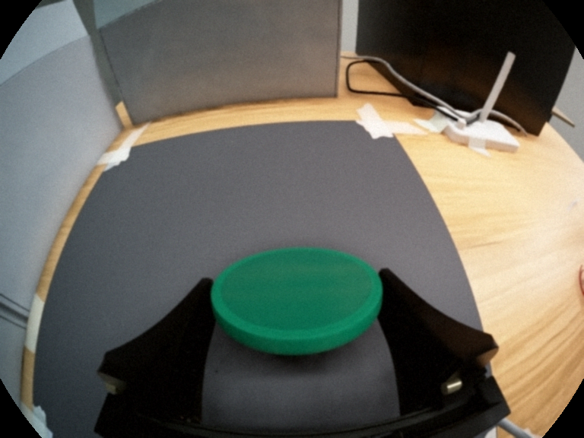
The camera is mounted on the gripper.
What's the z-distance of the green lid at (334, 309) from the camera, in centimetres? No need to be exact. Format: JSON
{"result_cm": 9}
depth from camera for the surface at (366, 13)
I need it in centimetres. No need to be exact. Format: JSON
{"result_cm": 39}
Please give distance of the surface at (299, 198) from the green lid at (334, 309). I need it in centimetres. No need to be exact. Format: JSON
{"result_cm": 12}
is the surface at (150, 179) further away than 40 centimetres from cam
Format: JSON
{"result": false}
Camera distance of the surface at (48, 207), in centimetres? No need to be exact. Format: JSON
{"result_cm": 16}
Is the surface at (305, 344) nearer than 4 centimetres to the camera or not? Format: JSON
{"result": false}
